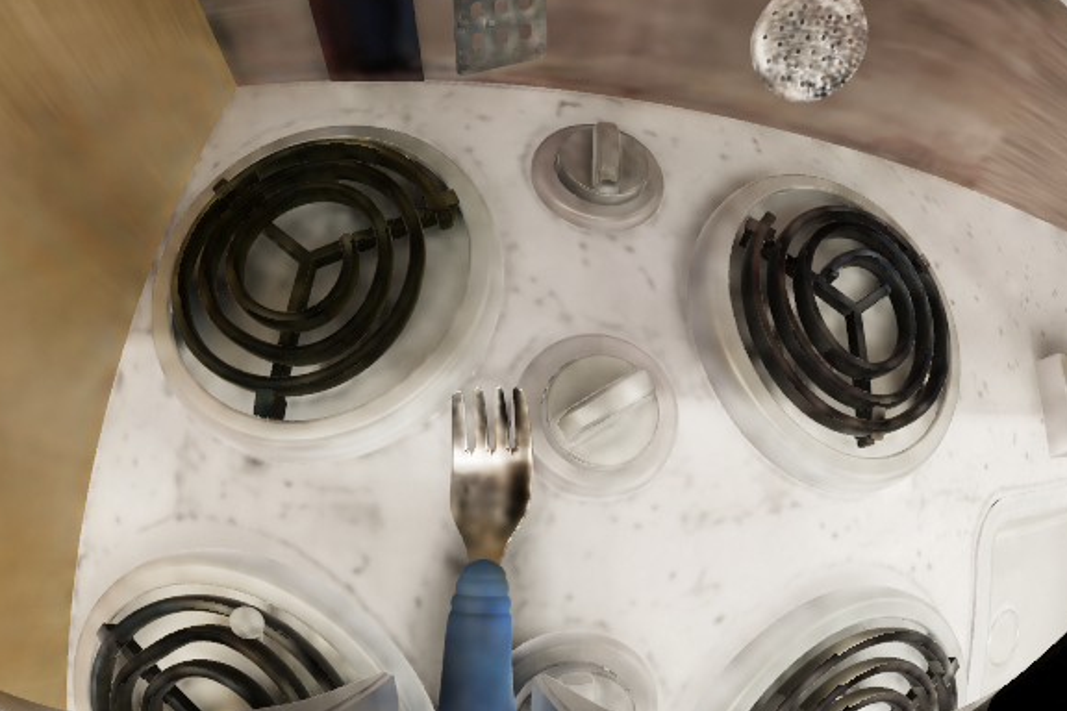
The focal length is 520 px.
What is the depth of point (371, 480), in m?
0.151
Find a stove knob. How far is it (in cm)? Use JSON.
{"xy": [584, 424], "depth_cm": 13.8}
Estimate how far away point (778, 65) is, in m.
0.138
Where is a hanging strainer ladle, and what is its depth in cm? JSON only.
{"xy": [793, 80], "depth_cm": 14.1}
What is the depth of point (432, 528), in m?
0.146
